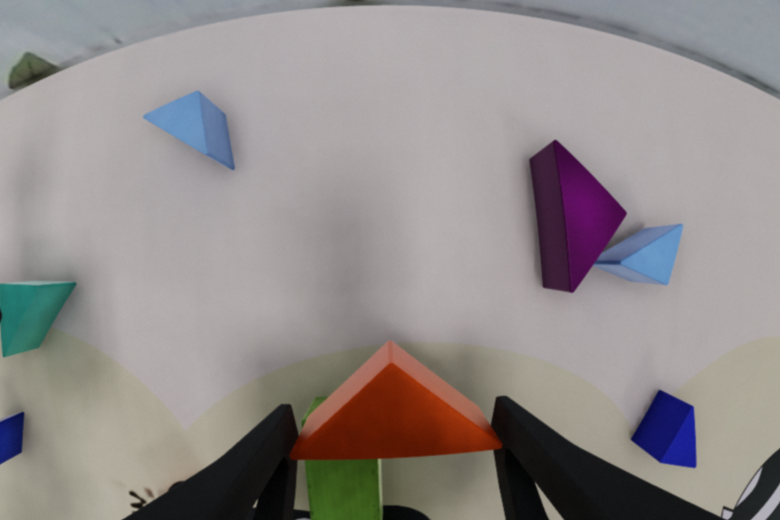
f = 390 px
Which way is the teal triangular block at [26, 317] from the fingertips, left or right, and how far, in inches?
7.0 left
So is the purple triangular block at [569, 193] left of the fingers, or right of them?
right
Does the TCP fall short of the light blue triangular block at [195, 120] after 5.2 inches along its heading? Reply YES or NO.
NO
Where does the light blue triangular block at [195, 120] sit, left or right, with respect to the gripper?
left
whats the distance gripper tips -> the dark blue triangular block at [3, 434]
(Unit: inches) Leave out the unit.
9.8
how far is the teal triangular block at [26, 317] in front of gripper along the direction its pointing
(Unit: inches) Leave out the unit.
1.6
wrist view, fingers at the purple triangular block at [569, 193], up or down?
up
